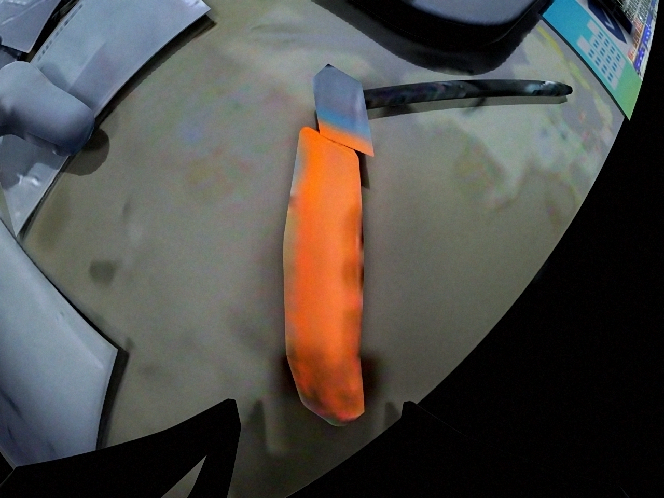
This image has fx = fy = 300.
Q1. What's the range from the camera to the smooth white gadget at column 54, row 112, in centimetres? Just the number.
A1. 9.6

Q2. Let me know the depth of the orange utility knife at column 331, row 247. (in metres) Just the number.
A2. 0.111

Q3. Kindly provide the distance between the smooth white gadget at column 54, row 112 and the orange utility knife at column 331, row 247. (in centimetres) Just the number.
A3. 16.2

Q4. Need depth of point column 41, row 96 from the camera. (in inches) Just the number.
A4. 3.6

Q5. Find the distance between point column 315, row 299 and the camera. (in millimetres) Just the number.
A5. 112

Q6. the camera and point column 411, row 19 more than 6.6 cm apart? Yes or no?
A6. yes

